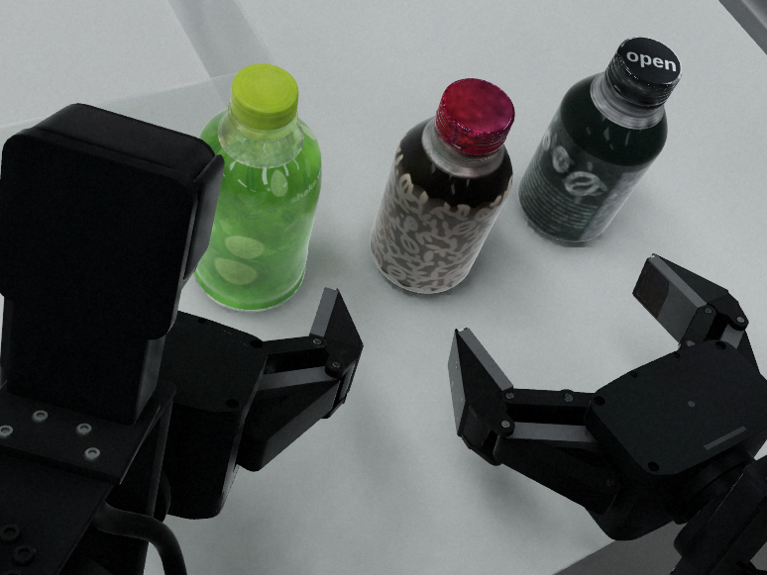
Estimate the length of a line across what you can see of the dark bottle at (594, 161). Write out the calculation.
True size ≈ 6.4 cm
Opposite edges: (544, 133), (636, 184)
Size in the image = √((636 − 544)² + (184 − 133)²) = 105 px
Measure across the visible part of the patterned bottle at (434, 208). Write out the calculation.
True size ≈ 6.2 cm
Opposite edges: (384, 188), (489, 230)
Size in the image = √((489 − 384)² + (230 − 188)²) = 113 px
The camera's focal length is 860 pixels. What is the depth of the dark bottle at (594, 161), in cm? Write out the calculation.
Distance from the camera = focal length × true size / size in the image = 860 × 6.4 / 105 = 52.4 cm
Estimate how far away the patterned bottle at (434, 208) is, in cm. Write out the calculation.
Distance from the camera = focal length × true size / size in the image = 860 × 6.2 / 113 = 47.2 cm
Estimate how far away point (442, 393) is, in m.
0.49
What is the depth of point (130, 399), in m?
0.23
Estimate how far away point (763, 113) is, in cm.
66.5
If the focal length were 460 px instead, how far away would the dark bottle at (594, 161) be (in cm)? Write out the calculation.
Distance from the camera = focal length × true size / size in the image = 460 × 6.4 / 105 = 28.0 cm
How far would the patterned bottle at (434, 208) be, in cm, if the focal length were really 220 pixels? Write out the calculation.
Distance from the camera = focal length × true size / size in the image = 220 × 6.2 / 113 = 12.1 cm
